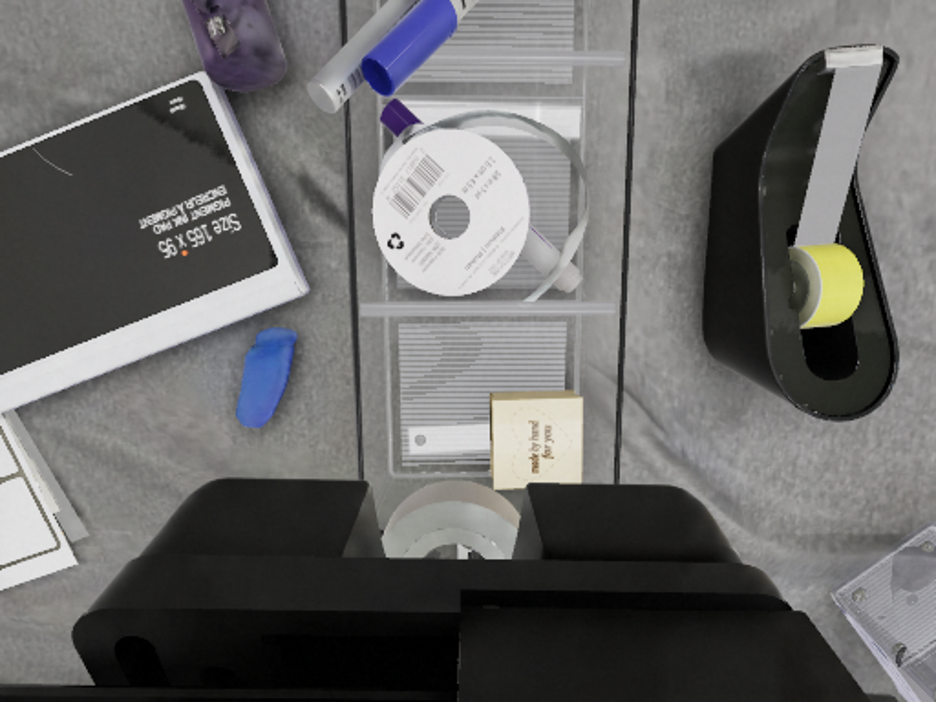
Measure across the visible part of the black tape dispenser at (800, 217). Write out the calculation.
True size ≈ 15.1 cm
Opposite edges: (800, 64), (800, 411)
Size in pixels = 411 - 64 = 347 px
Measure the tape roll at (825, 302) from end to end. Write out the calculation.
True size ≈ 3.9 cm
Opposite edges: (825, 243), (825, 327)
Size in pixels = 327 - 243 = 84 px
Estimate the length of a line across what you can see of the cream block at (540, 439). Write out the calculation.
True size ≈ 5.1 cm
Opposite edges: (489, 439), (583, 439)
Size in pixels = 583 - 489 = 94 px
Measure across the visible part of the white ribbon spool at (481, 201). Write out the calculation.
True size ≈ 9.7 cm
Opposite edges: (475, 292), (488, 109)
Size in pixels = √((488 - 475)² + (292 - 109)²) = 183 px
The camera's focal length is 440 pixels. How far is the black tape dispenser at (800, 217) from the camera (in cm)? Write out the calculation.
Distance from the camera = focal length × true size / size in pixels = 440 × 15.1 / 347 = 19.1 cm
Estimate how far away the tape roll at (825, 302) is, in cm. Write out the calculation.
Distance from the camera = focal length × true size / size in pixels = 440 × 3.9 / 84 = 20.4 cm
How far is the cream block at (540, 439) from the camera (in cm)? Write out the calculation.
Distance from the camera = focal length × true size / size in pixels = 440 × 5.1 / 94 = 23.9 cm
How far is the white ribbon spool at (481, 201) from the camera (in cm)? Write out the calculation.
Distance from the camera = focal length × true size / size in pixels = 440 × 9.7 / 183 = 23.3 cm
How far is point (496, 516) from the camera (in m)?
0.138
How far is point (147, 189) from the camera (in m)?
0.227
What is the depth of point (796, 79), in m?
0.185
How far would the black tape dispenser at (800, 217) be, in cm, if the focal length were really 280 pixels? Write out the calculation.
Distance from the camera = focal length × true size / size in pixels = 280 × 15.1 / 347 = 12.2 cm
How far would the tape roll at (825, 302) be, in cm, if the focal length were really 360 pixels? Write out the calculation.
Distance from the camera = focal length × true size / size in pixels = 360 × 3.9 / 84 = 16.7 cm
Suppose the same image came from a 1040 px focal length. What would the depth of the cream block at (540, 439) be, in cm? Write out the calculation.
Distance from the camera = focal length × true size / size in pixels = 1040 × 5.1 / 94 = 56.4 cm
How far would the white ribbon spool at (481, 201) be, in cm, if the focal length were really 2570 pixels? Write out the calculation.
Distance from the camera = focal length × true size / size in pixels = 2570 × 9.7 / 183 = 136.2 cm
